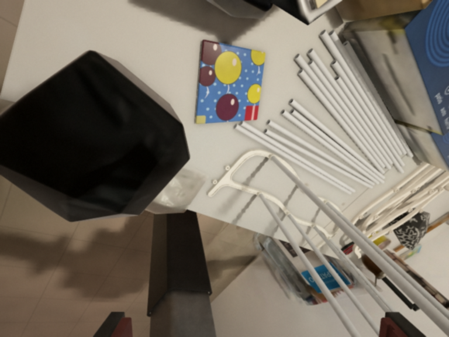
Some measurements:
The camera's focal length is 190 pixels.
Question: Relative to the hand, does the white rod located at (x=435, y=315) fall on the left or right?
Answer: right

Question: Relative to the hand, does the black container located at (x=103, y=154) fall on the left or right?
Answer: left

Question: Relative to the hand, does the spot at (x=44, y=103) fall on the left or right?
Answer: left

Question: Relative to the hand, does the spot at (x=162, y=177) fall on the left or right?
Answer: left

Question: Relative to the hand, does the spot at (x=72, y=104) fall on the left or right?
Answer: left

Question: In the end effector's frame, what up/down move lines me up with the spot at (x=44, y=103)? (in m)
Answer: 0.106 metres up

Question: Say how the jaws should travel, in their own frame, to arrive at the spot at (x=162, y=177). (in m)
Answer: 0.091 metres left / 0.028 metres up / 0.165 metres forward

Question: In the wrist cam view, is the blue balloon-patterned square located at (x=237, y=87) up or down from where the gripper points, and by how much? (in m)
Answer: 0.175 metres up

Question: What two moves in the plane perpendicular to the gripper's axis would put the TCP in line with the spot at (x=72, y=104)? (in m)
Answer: 0.149 metres left / 0.106 metres up

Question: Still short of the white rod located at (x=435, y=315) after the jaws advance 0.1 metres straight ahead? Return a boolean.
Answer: false

